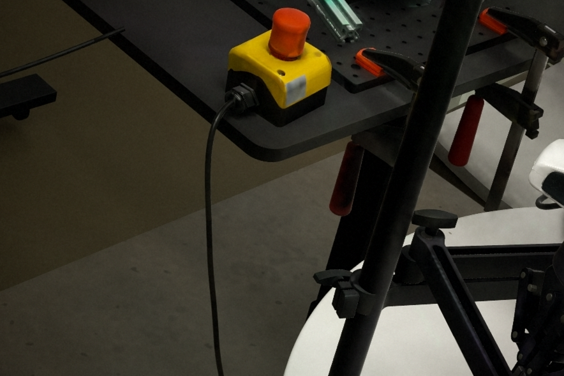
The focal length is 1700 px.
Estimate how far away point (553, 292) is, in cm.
127.8
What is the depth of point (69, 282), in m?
2.720
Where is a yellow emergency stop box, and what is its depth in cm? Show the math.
Location: (273, 75)
Edge pixels: (228, 63), (325, 95)
Span in the image = √((325 − 228)² + (95 − 63)²) = 102 px
Real span ≈ 10.8 cm
Distance from the camera = focal length × real span / span in the image = 1700 × 10.8 / 102 = 180.0 cm
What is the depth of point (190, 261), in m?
2.832
